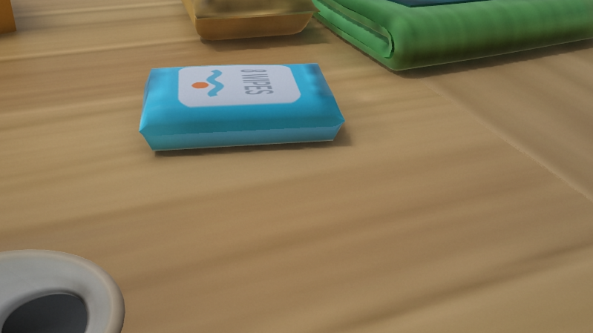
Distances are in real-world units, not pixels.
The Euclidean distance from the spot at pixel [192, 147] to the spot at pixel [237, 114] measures 25 mm.
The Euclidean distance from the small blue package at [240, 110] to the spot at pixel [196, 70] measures 43 mm.
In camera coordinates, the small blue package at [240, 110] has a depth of 270 mm.
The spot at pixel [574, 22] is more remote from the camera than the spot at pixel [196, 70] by 87 mm.
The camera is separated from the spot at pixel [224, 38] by 405 mm.
